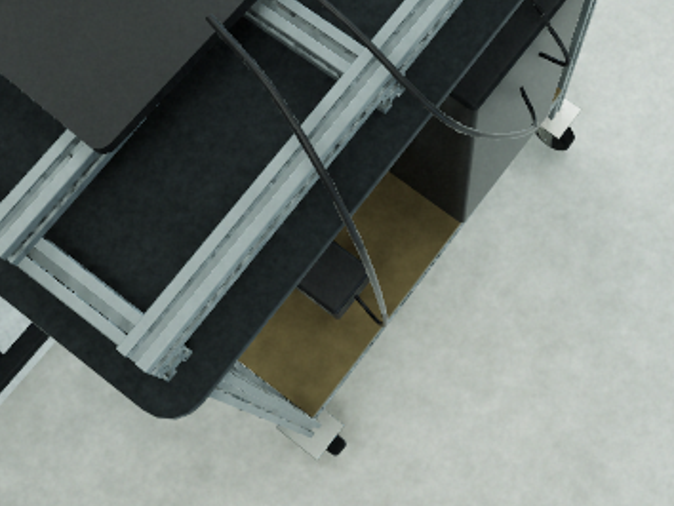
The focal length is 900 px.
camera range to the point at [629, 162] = 112 centimetres.
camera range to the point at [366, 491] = 105 centimetres.
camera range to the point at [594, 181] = 112 centimetres.
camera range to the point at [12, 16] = 48 centimetres.
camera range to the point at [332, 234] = 48 centimetres.
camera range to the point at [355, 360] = 92 centimetres.
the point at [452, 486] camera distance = 104 centimetres.
